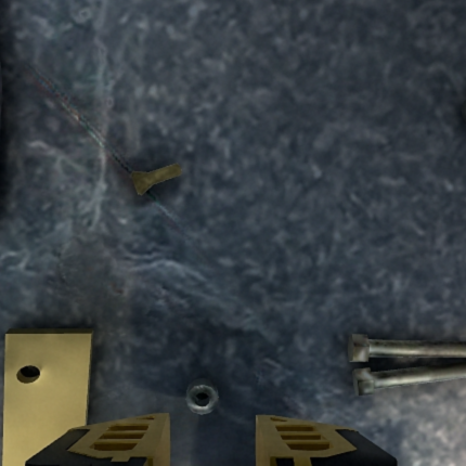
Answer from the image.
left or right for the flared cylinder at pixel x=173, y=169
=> left
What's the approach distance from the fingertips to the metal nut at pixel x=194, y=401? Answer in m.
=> 0.012 meters
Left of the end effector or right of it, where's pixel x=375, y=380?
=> right
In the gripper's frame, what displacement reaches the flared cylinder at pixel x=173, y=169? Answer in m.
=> left 0.012 meters / up 0.083 meters / forward 0.011 meters
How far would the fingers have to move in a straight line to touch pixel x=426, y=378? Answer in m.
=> 0.073 meters
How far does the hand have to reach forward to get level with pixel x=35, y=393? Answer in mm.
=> 11 millimeters
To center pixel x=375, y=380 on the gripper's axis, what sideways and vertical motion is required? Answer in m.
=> right 0.054 meters / up 0.013 meters
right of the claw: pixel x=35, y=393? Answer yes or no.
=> no
